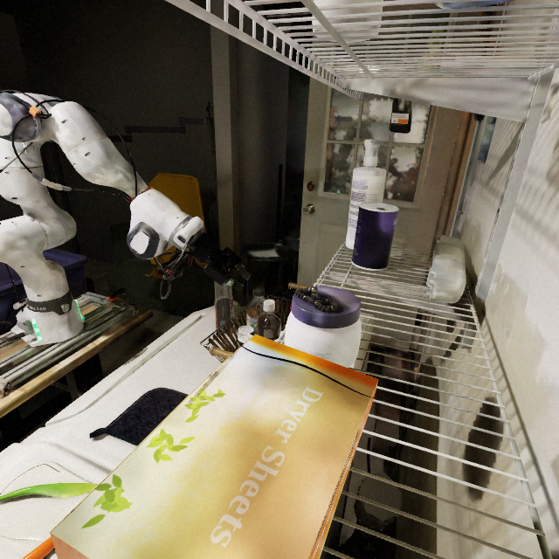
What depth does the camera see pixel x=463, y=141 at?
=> 69.9 inches
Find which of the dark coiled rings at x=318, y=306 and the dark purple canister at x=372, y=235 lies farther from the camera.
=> The dark purple canister
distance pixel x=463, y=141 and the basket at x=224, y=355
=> 67.1 inches
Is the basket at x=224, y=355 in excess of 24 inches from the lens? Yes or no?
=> Yes
